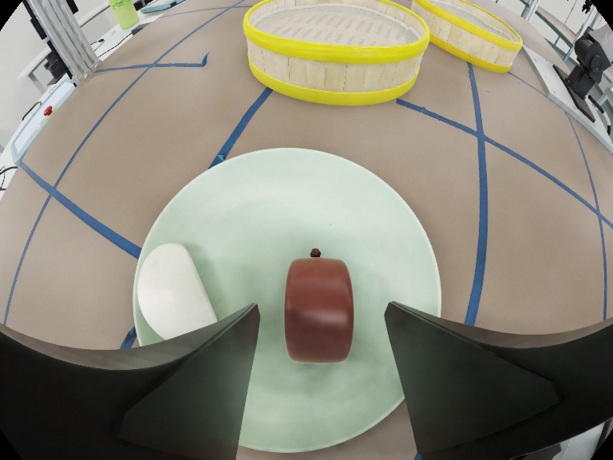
sideways move needed to align with point 479,315 in centimetres? A rough figure will do. Use signs: + is right.

12

What's the range from the camera to point 194,90 in centimetres? A rough figure will do.

25

What side-to-side motion aligns the claw with point 168,299 in centimetres? A rough figure will do. Use signs: + is right.

-8

Is point 194,90 located on the left relative to the gripper in this image? Yes or no?

yes

Teleop check — nudging the hand 3 cm forward, would it still be short of point 479,315? Yes or no?

no

